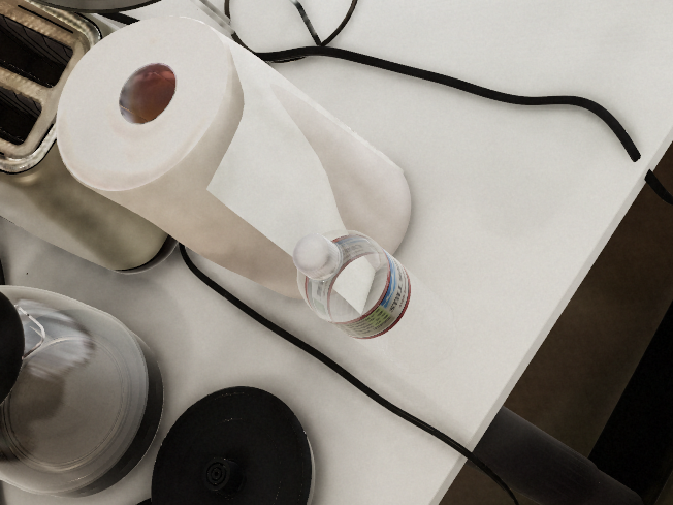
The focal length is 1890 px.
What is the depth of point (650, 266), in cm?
215.0
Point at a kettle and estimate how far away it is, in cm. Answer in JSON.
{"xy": [41, 369], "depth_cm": 138.1}
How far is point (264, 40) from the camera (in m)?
1.555
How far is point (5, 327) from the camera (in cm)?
136.2
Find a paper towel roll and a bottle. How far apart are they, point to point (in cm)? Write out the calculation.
Paper towel roll: at (229, 120), depth ≈ 122.6 cm
Bottle: at (381, 298), depth ≈ 128.5 cm
Gap in the image plane ≈ 15.2 cm
Depth gap = 128.5 - 122.6 = 5.9 cm
Distance = √(gap in the image plane² + depth gap²) = √(15.2² + 5.9²) = 16.3 cm
